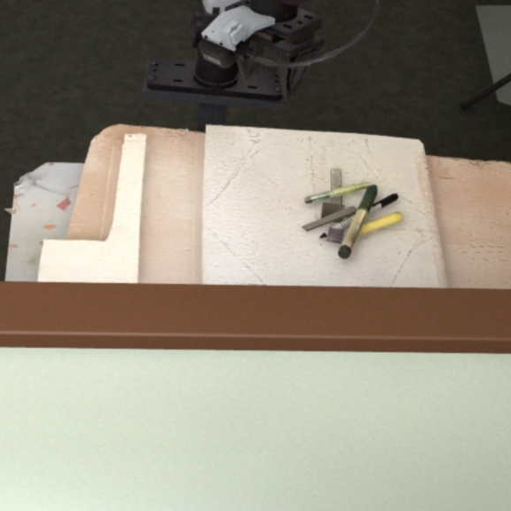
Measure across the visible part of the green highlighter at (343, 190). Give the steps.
True span ≈ 8.6 cm
Opposite edges: (304, 201), (369, 183)
Span in the image = √((369 - 304)² + (201 - 183)²) = 67 px
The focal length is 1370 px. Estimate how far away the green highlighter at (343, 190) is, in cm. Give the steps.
Distance from the camera = focal length × true span / span in the image = 1370 × 8.6 / 67 = 175.9 cm
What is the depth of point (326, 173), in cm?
180.8
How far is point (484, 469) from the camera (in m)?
1.310
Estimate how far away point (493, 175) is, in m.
1.862
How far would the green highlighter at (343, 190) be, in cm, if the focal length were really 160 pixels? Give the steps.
Distance from the camera = focal length × true span / span in the image = 160 × 8.6 / 67 = 20.5 cm
